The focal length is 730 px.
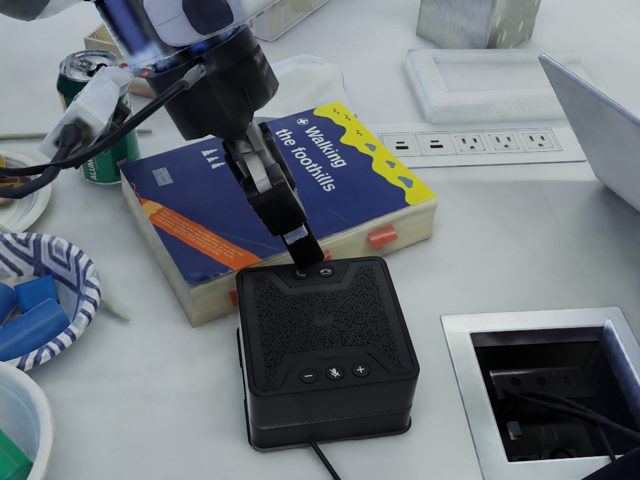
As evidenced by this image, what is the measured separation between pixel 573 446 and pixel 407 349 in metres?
0.248

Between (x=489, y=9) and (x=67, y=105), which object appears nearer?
(x=67, y=105)

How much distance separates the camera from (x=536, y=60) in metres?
0.900

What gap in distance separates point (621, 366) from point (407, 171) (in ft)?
0.830

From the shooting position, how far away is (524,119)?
83.7 cm

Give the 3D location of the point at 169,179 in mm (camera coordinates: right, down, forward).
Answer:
(-139, -56, 676)

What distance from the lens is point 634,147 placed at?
0.567 m

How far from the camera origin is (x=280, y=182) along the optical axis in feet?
1.494

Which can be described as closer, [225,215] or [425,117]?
[225,215]

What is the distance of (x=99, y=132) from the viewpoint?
0.415 m

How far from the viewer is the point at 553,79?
0.602 metres

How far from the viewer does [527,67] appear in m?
0.894

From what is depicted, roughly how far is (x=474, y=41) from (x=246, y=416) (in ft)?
1.916

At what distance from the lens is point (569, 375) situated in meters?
0.633

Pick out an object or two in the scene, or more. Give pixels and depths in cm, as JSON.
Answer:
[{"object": "laptop", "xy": [617, 129], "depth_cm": 56.8}]

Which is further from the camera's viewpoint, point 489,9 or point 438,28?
point 438,28

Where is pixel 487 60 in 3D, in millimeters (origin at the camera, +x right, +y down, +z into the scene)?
(205, -219, 896)

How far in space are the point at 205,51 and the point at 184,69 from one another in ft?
0.057
